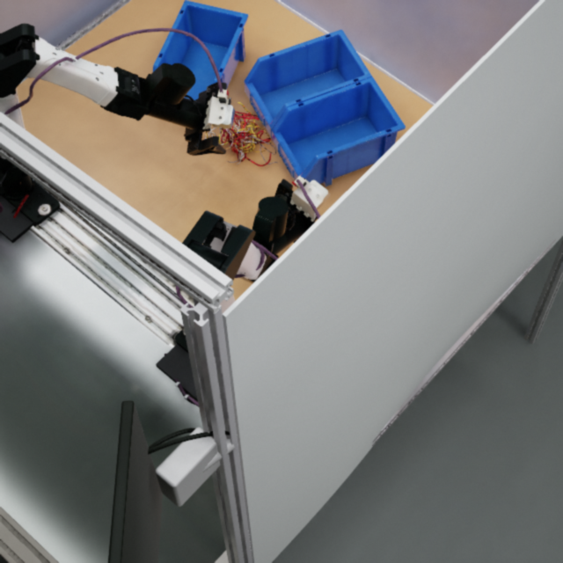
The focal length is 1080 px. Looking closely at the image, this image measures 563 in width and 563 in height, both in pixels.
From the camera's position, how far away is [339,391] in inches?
64.78

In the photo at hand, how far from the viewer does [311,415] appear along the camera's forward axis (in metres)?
1.601

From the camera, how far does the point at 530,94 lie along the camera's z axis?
1.517 metres

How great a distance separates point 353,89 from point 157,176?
1.524 feet

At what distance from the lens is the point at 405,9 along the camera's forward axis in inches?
90.04

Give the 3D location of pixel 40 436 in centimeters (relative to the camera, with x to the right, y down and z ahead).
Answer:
(-45.8, 29.5, 204.3)

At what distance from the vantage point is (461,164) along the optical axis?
145.1 centimetres

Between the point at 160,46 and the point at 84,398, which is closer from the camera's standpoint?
the point at 84,398

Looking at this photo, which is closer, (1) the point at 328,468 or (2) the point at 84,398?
(1) the point at 328,468

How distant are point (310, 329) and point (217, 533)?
2.381 feet

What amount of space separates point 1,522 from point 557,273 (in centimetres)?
147.5

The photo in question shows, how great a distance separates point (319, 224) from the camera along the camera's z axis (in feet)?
3.818

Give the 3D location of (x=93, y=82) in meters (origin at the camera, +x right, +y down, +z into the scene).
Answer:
(-0.354, -0.376, 2.031)

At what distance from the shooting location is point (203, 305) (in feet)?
3.514

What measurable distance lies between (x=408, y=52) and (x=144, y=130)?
61.2cm

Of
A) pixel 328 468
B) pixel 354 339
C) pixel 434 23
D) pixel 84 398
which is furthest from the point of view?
pixel 434 23

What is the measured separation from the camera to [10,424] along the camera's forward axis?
2.056 m

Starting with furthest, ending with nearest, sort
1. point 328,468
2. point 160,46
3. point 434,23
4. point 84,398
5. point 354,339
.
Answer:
point 160,46 > point 434,23 > point 84,398 > point 328,468 > point 354,339

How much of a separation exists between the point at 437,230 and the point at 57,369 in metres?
0.905

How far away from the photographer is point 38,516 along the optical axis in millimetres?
1964

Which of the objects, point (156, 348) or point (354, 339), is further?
point (156, 348)

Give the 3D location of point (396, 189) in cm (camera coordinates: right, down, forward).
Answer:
(13.8, -11.1, 129.7)

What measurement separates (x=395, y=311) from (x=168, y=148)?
36.49 inches
